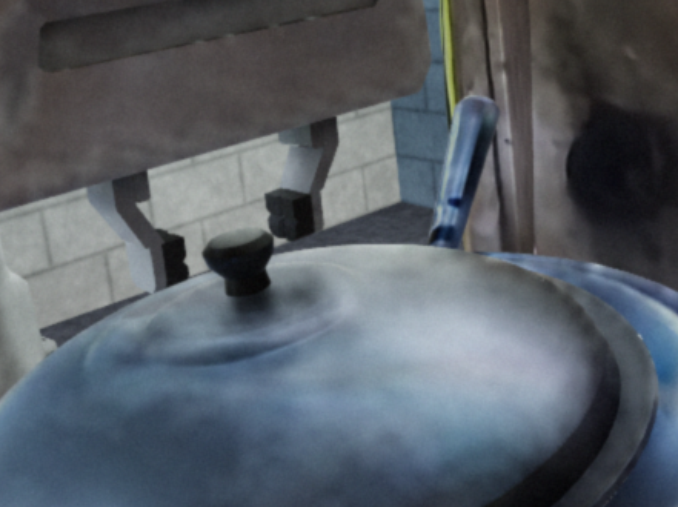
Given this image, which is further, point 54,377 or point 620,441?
point 54,377

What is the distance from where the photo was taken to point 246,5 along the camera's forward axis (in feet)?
1.050

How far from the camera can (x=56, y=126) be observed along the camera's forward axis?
10.97 inches

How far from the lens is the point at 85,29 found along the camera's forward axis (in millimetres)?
281

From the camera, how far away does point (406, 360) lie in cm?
30.5

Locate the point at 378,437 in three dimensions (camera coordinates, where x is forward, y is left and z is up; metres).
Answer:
(0.279, -0.010, -0.051)

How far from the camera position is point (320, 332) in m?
0.324

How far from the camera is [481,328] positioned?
1.062ft

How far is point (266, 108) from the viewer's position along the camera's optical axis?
33.1cm

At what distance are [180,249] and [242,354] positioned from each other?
4.3cm

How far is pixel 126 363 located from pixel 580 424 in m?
0.152

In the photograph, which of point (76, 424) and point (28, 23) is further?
point (76, 424)

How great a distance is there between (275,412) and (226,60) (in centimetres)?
11.8

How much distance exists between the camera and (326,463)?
27.3 centimetres

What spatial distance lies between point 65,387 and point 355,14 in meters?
0.175

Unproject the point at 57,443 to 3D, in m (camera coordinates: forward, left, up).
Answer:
(0.308, 0.092, -0.062)
